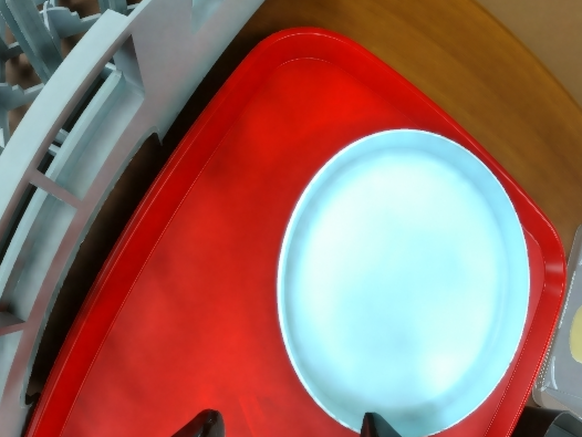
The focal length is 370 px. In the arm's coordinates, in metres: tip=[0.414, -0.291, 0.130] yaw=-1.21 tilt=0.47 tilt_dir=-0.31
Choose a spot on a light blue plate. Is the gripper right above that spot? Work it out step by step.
Light blue plate: at (423, 292)
Spot straight below the gripper: (236, 354)
Gap right in the image: about 0.114 m
Gap up in the image: about 0.034 m
Image right, in the arm's axes = (cos(yaw), sin(yaw)) = (cos(-1.21), sin(-1.21)) = (0.353, -0.936)
Image up, in the arm's axes = (-sin(yaw), cos(yaw)) = (0.936, 0.353)
Move = gap right * image right + gap up * image up = 0.114 * (0.353, -0.936) + 0.034 * (0.936, 0.353) = (0.072, -0.095) m
Target = tip + move = (0.414, -0.291) + (0.072, -0.095) = (0.486, -0.386) m
Distance to move = sqrt(0.072^2 + (-0.095)^2) = 0.119 m
Lined up (within 0.02 m)? 0.119 >= 0.02, so no
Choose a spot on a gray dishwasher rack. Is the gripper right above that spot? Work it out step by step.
Gray dishwasher rack: at (136, 99)
Spot straight below the gripper: (236, 354)
Gap right in the image: about -0.054 m
Gap up in the image: about 0.110 m
Image right, in the arm's axes = (cos(yaw), sin(yaw)) = (cos(-1.21), sin(-1.21)) = (0.353, -0.936)
Image up, in the arm's axes = (-sin(yaw), cos(yaw)) = (0.936, 0.353)
Move = gap right * image right + gap up * image up = -0.054 * (0.353, -0.936) + 0.110 * (0.936, 0.353) = (0.084, 0.089) m
Target = tip + move = (0.414, -0.291) + (0.084, 0.089) = (0.498, -0.202) m
Distance to move = sqrt(0.084^2 + 0.089^2) = 0.122 m
Lined up (within 0.02 m)? 0.122 >= 0.02, so no
